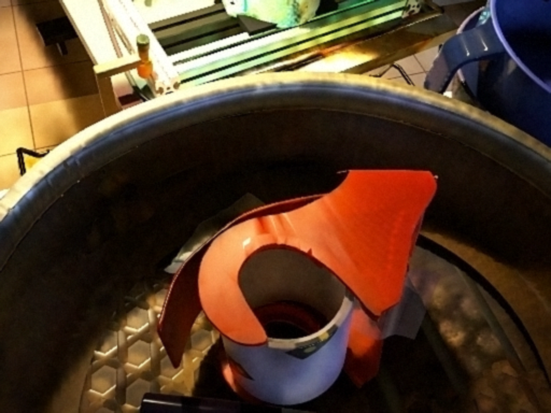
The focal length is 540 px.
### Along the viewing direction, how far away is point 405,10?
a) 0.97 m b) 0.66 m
a

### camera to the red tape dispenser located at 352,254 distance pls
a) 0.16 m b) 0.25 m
a

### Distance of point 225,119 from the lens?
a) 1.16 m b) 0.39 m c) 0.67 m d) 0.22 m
d

